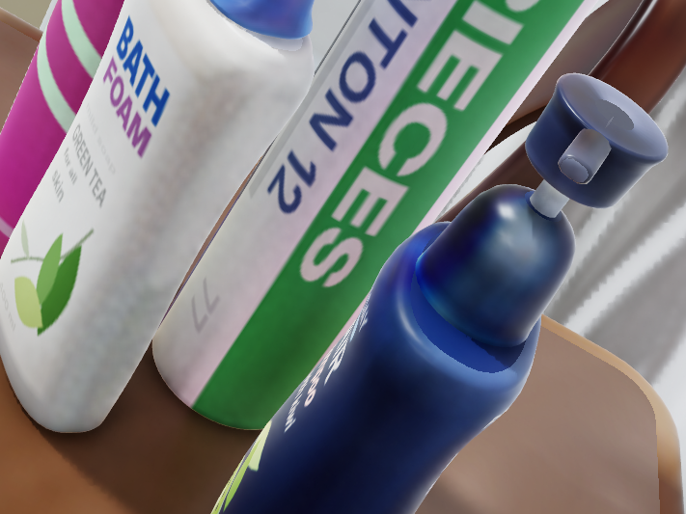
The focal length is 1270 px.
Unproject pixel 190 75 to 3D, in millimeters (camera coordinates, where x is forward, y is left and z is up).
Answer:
(398, 48, 57)

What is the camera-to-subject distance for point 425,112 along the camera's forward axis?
1.445ft

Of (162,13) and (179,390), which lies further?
(179,390)

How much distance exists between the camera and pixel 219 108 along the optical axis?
0.398 m

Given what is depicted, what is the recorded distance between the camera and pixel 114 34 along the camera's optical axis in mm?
442

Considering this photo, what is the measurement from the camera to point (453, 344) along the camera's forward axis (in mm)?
346

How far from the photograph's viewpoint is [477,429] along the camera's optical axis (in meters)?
0.353

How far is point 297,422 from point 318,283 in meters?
0.113

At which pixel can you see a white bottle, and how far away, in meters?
(235, 66), 0.389 meters

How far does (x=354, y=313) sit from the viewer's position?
50.9 cm

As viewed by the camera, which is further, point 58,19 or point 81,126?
point 58,19

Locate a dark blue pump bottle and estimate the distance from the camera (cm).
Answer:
(365,487), 36.5 cm

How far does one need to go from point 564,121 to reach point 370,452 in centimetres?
10.8

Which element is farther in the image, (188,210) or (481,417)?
(188,210)

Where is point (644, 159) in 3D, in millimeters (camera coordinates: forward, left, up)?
(321, -76, 25)

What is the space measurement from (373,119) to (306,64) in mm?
52

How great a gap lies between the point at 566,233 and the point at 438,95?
10.5 cm

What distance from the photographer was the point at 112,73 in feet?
1.437

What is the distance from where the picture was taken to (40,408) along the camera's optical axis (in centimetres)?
48.2
